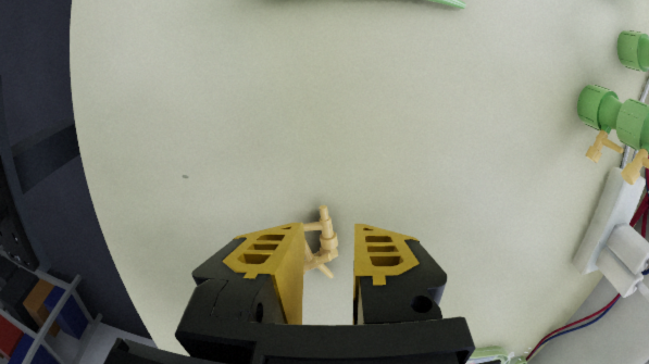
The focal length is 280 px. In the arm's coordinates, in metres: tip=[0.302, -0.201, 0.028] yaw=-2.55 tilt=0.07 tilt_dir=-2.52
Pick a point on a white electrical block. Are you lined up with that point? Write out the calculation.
White electrical block: pixel (620, 195)
Where the gripper would land: (328, 202)
Error right in the picture ≈ 0.245 m
Error up in the picture ≈ 0.006 m
Picture right, in the arm's axes = (cos(yaw), sin(yaw)) = (cos(-2.55), sin(-2.55)) = (-0.830, -0.558)
Picture up, in the arm's axes = (-sin(yaw), cos(yaw)) = (0.558, -0.830)
Move = error right * picture right + error up * picture up = 0.245 * (-0.830, -0.558) + 0.006 * (0.558, -0.830) = (-0.200, -0.142) m
Goal = tip + move = (0.302, -0.201) + (-0.200, -0.142) = (0.102, -0.343) m
Length of the move = sqrt((-0.200)^2 + (-0.142)^2) = 0.245 m
Lined up (within 0.02 m)? 0.245 >= 0.02, so no
